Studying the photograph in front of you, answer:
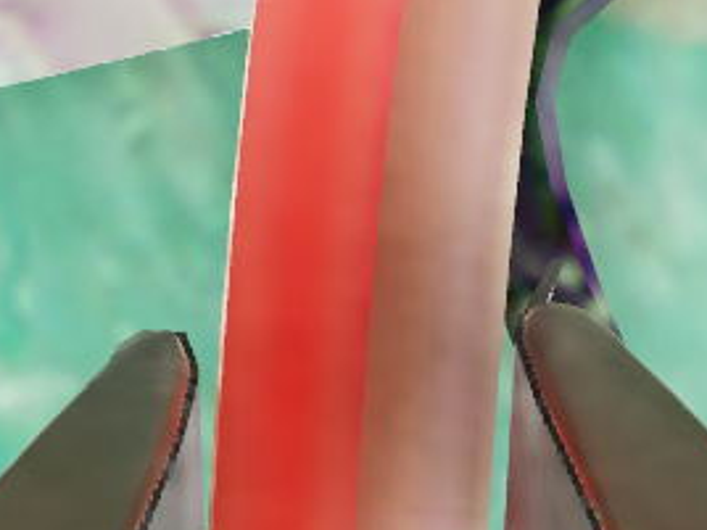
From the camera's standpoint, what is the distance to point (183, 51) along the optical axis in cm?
15.2

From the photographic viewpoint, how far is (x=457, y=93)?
0.111 meters

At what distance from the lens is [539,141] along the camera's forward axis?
0.467ft

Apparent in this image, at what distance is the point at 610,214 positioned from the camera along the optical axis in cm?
15.2

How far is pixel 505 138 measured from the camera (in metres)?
0.112

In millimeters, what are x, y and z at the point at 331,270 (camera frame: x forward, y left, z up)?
(109, 1, 0)

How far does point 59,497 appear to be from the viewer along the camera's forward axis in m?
0.081

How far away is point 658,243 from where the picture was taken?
15.2 centimetres

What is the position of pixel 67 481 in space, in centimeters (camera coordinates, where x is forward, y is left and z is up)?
(8.3, 1.3, -1.0)

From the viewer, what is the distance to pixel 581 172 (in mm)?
152

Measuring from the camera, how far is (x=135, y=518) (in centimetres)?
7.9

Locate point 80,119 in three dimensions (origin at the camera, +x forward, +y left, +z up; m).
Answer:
(0.153, 0.022, 0.012)
